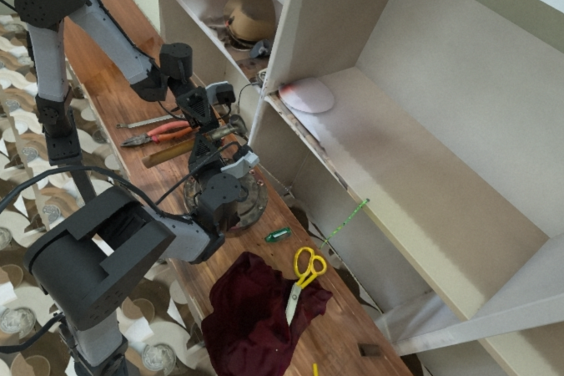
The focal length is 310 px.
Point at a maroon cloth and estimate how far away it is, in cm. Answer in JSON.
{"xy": [227, 337], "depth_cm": 64.9}
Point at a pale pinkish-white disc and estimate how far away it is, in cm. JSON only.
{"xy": [309, 88], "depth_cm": 80.8}
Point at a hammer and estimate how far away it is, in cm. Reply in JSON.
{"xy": [179, 149], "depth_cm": 67.1}
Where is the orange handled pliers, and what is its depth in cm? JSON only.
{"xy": [145, 139], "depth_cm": 90.7}
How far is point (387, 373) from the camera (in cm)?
67.2
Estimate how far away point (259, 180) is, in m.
0.82
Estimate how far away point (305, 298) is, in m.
0.72
